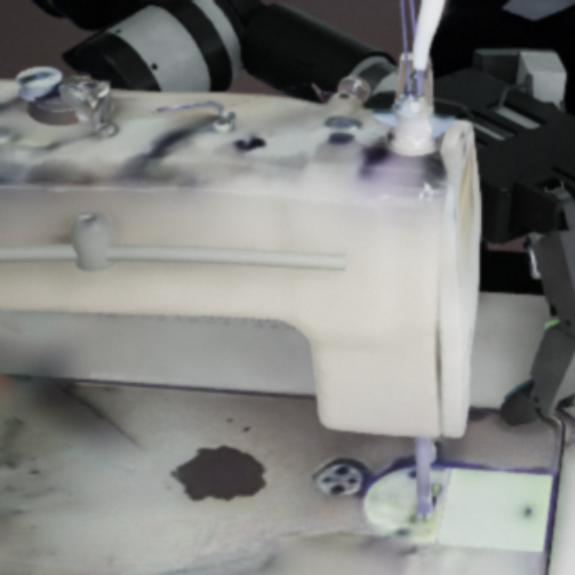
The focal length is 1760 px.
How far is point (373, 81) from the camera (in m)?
1.02
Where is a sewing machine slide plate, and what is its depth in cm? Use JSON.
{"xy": [488, 517], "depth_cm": 93.9}
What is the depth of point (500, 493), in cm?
95.5
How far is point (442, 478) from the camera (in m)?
0.96
